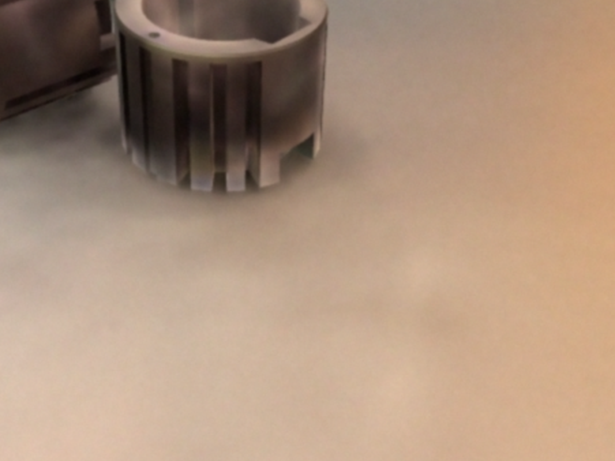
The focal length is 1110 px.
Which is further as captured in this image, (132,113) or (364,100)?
(364,100)

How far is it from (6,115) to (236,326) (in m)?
0.09

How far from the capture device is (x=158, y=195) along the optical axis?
0.871ft

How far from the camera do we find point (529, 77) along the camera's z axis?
1.047 ft

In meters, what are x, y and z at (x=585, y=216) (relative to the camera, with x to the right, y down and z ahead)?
(0.067, -0.003, 0.266)

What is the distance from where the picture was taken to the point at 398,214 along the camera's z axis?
263 millimetres

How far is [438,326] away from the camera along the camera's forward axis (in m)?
0.23

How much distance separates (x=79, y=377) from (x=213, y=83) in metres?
0.07

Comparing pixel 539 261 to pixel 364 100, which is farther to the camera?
pixel 364 100

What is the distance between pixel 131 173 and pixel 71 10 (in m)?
0.04

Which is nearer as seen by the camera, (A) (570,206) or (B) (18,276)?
(B) (18,276)

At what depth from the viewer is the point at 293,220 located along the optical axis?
0.26m

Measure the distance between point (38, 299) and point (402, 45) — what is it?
0.478 ft

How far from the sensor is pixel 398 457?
0.668 ft

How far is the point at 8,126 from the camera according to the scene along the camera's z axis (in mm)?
287

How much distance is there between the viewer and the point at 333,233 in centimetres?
25.6

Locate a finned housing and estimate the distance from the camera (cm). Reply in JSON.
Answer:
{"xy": [242, 82], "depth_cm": 24.9}

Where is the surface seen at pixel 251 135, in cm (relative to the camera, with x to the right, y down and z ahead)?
(-1.3, -2.3, 26.5)
